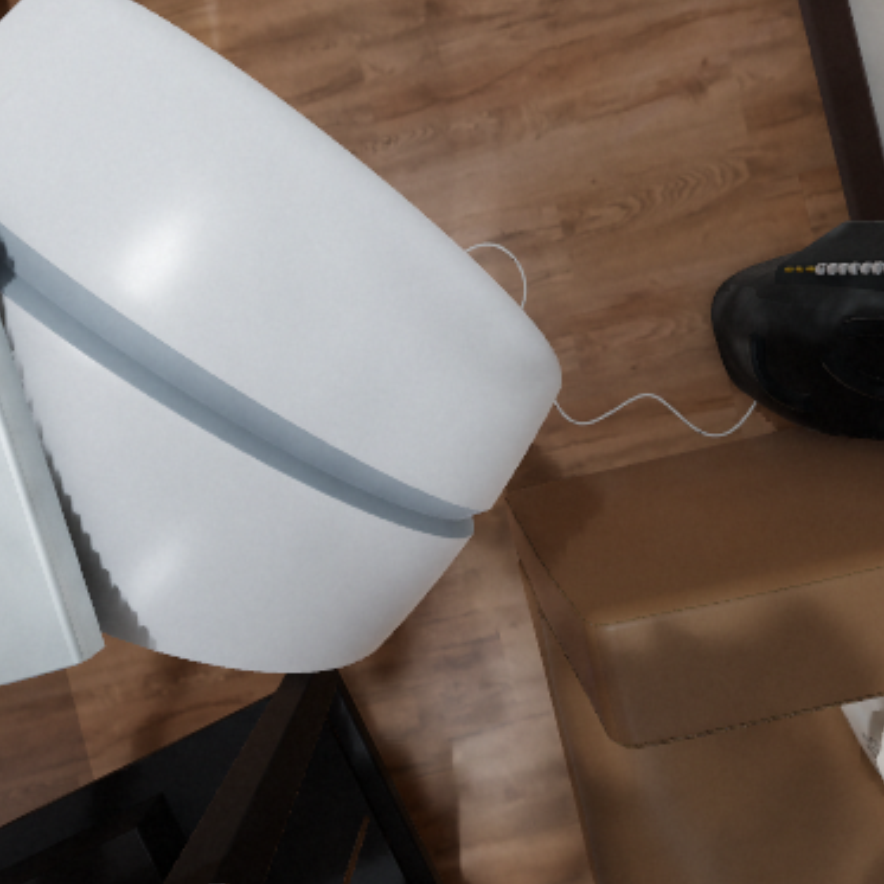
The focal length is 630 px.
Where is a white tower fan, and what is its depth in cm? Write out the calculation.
Pixel: (171, 226)
Opposite edges: (56, 491), (343, 148)
Apparent span = sqrt((343 - 56)^2 + (491 - 148)^2) = 447 px
True span ≈ 8.8 cm
Depth = focal length * true span / apparent span = 630 * 8.8 / 447 = 12.4 cm
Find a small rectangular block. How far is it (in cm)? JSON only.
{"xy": [8, 626], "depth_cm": 11.6}
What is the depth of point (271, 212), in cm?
12.4
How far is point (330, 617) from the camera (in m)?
0.16
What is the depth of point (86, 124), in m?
0.12
